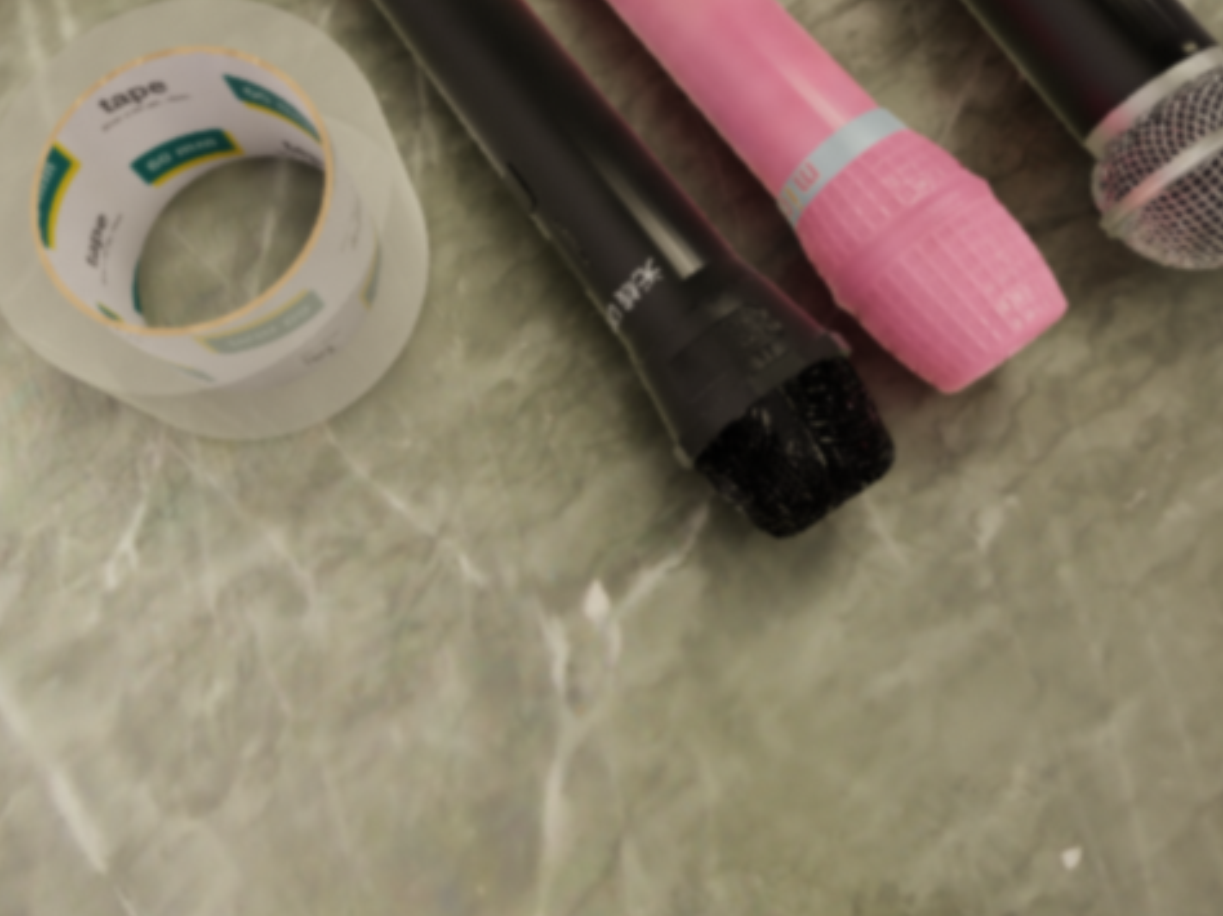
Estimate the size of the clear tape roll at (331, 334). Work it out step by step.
True size ≈ 12.0 cm
Opposite edges: (9, 108), (417, 312)
Size in the image = √((417 - 9)² + (312 - 108)²) = 456 px
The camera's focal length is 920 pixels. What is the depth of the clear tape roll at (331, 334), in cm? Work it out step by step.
Distance from the camera = focal length · true size / size in the image = 920 · 12.0 / 456 = 24.2 cm
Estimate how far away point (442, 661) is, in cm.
25.7
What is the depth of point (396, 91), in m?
0.295
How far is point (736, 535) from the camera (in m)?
0.257
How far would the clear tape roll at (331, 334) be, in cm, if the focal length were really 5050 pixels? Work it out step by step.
Distance from the camera = focal length · true size / size in the image = 5050 · 12.0 / 456 = 132.9 cm
